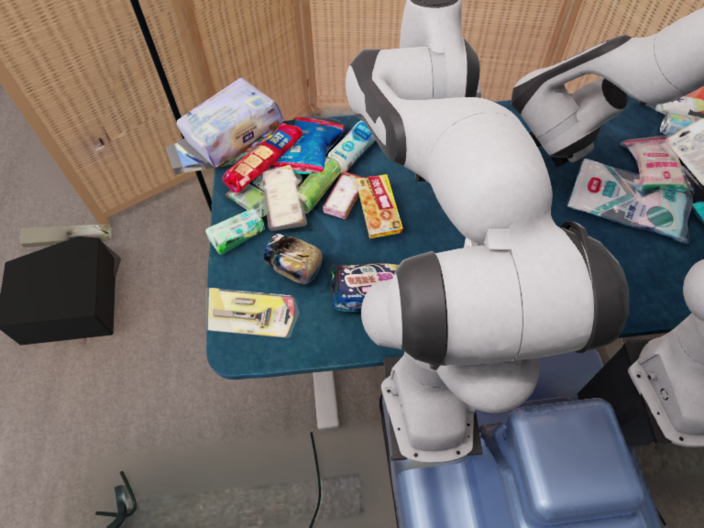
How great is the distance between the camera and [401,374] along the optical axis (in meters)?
1.06

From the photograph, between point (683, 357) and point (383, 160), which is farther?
point (383, 160)

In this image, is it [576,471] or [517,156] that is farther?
[576,471]

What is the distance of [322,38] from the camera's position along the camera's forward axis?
233.1 cm

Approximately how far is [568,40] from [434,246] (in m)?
1.41

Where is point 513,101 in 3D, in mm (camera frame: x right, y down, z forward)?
(321, -322, 1123)

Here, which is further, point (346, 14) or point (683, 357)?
point (346, 14)

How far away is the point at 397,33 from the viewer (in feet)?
7.51

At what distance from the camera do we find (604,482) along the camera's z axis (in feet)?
3.33

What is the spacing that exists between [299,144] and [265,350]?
54.4cm

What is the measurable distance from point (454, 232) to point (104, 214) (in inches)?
59.54

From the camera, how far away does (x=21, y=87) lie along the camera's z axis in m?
1.70

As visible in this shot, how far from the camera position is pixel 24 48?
5.318 ft

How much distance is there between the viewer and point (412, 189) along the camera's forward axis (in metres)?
1.41

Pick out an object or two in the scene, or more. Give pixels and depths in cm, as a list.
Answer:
- red cracker package (235, 176): 138.0 cm
- pink snack bag (654, 152): 140.7 cm
- white rectangular package (291, 207): 132.8 cm
- yellow blister pack (280, 313): 123.6 cm
- lavender tissue package (245, 116): 142.8 cm
- brown jar (284, 260): 122.0 cm

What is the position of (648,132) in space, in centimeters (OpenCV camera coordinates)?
(77.9, -34.5, 148.9)

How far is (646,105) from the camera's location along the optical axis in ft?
5.05

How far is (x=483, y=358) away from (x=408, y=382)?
53.5cm
